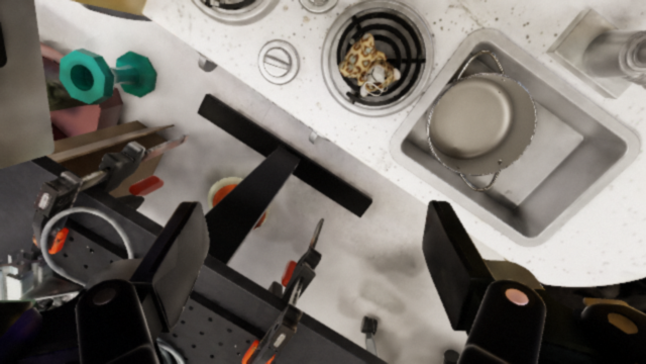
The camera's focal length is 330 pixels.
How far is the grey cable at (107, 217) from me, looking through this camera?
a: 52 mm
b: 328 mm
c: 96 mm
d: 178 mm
b
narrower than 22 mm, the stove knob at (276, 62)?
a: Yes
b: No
b
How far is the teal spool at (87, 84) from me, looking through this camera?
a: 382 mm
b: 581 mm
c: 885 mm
c
